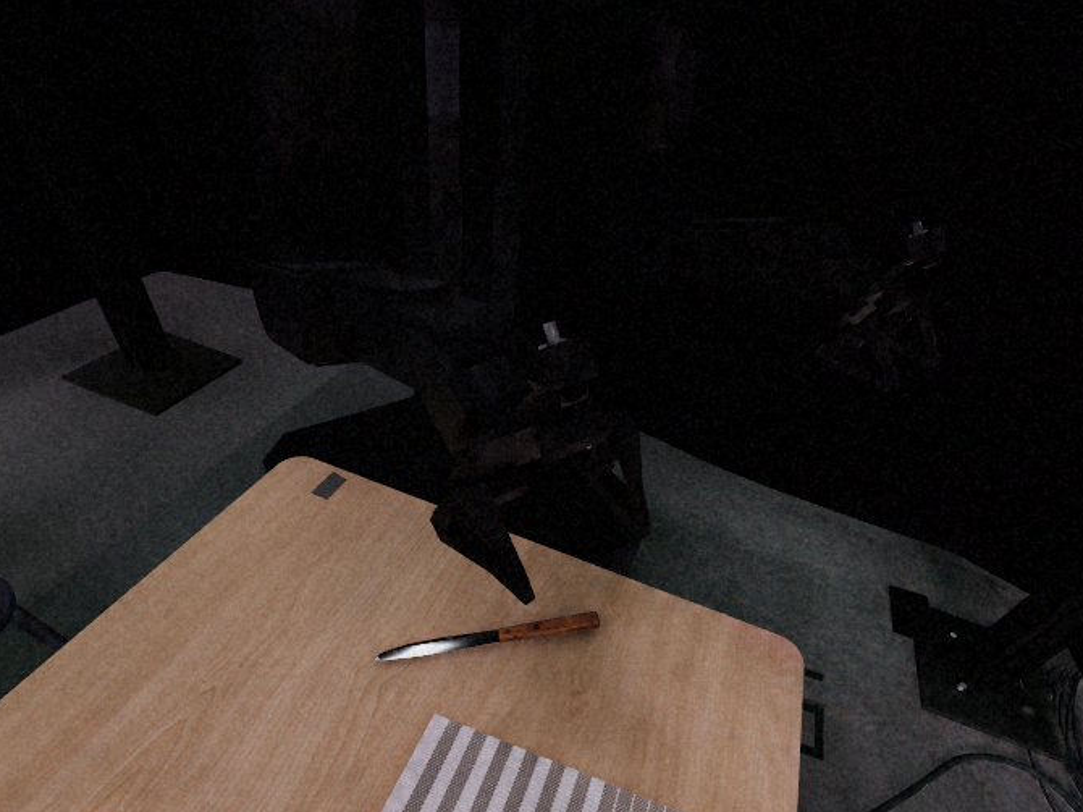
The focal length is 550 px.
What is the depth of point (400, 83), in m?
0.641
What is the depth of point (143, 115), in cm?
131.9
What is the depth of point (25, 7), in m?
1.039
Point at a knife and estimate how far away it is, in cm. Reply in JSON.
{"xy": [592, 621], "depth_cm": 52.8}
